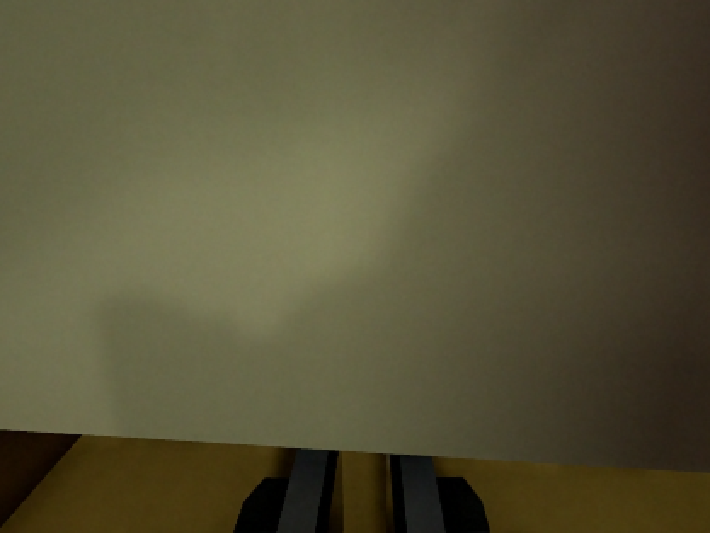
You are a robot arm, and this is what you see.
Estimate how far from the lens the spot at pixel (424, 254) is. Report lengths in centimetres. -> 7
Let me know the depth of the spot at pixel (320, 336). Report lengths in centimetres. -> 7
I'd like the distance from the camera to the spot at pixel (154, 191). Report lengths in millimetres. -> 68
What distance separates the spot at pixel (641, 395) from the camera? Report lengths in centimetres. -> 7
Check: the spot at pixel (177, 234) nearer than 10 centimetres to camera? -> yes
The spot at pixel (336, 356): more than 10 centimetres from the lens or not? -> no
